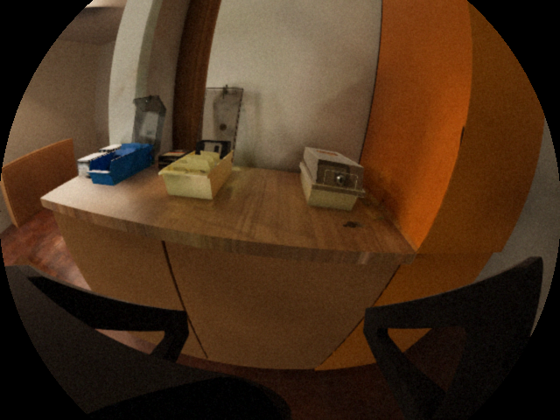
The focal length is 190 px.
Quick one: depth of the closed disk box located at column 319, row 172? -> 387 mm
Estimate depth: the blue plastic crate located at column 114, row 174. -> 392 mm
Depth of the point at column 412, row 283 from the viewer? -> 408 mm
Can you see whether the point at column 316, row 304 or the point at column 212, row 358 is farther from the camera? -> The point at column 212, row 358
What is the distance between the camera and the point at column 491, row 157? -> 214 mm
